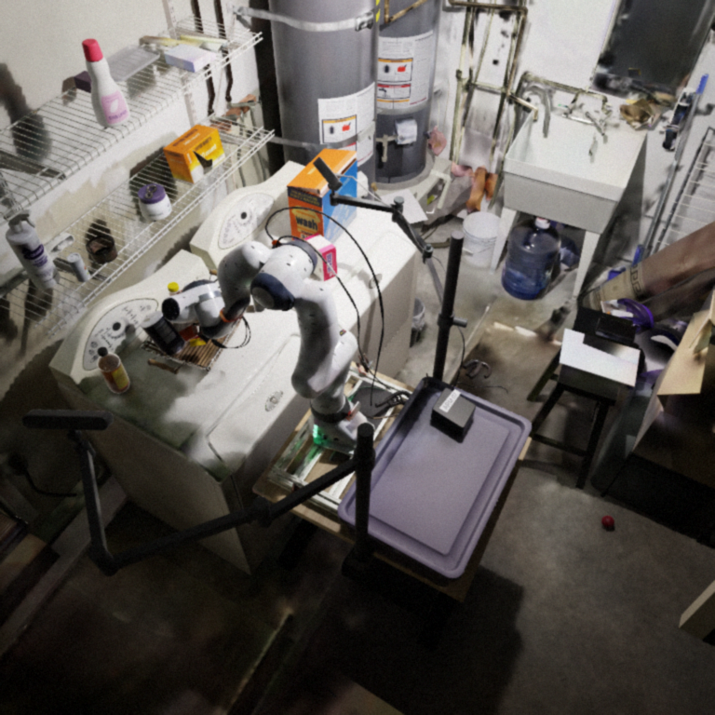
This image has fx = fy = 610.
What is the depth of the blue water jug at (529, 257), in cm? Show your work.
Physical span ≈ 26.0 cm
Edge pixels: (507, 251), (553, 264)
Apparent span = sqrt((553 - 507)^2 + (264 - 251)^2) = 48 px
Depth = focal length * physical span / apparent span = 610 * 26.0 / 48 = 330.4 cm
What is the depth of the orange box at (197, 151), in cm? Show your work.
Physical span ≈ 21.7 cm
Edge pixels: (171, 171), (219, 136)
Apparent span = sqrt((219 - 171)^2 + (171 - 136)^2) = 59 px
Depth = focal length * physical span / apparent span = 610 * 21.7 / 59 = 224.4 cm
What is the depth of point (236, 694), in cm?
228.1
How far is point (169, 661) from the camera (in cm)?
235.3
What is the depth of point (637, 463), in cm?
252.6
